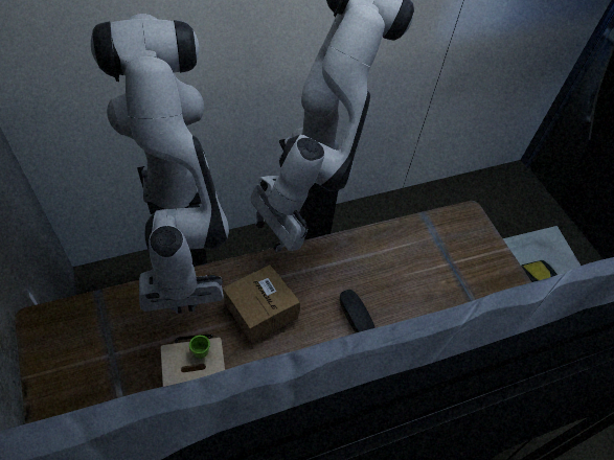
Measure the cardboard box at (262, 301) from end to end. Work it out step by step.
Real size ≈ 17.3 cm
Edge pixels: (234, 317), (289, 287)
Size in pixels = sqrt((289 - 234)^2 + (317 - 287)^2) = 63 px
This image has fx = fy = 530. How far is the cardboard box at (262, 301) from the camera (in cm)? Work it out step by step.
Distance from the camera = focal length * real size / size in pixels = 530 * 17.3 / 63 = 145.5 cm
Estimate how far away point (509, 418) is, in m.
0.998
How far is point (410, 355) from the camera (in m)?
0.636
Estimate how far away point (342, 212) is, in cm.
290.9
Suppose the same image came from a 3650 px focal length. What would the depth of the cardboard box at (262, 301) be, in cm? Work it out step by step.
Distance from the camera = focal length * real size / size in pixels = 3650 * 17.3 / 63 = 1002.3 cm
